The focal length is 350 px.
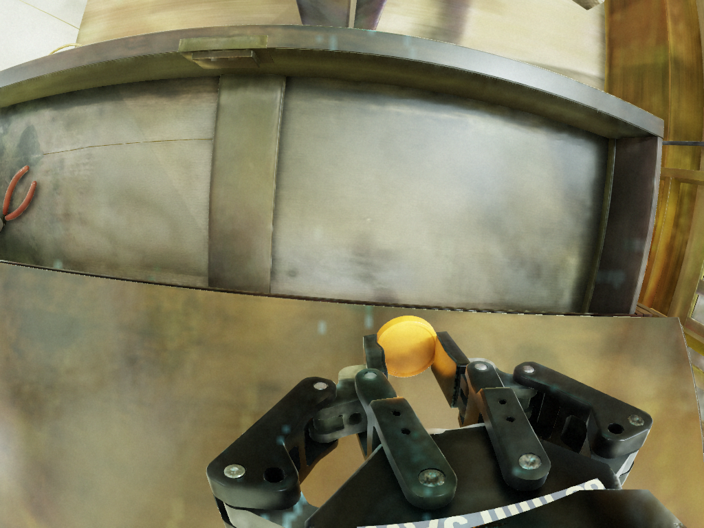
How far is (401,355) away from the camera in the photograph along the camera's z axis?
0.541 ft

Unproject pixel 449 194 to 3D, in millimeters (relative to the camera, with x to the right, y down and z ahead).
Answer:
(103, -74, 360)

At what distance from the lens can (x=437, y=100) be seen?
1.100 ft

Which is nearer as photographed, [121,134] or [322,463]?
[322,463]

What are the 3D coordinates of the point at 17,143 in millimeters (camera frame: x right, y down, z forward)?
(-464, -167, 312)

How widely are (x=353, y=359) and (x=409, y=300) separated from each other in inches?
6.80

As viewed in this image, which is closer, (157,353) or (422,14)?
(157,353)

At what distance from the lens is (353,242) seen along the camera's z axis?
36.8 centimetres

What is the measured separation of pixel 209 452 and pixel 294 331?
99 mm

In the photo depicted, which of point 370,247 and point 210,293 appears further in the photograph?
point 370,247

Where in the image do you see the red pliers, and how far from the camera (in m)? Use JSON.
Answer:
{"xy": [15, 181], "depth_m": 0.316}

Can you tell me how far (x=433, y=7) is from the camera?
0.887 meters

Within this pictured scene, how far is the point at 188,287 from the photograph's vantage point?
0.917 feet

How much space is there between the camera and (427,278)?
38.1 centimetres

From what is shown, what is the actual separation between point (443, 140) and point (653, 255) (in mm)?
764

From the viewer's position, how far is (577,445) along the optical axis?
0.319 feet

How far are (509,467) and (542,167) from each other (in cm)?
37.5

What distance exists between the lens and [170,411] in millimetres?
194
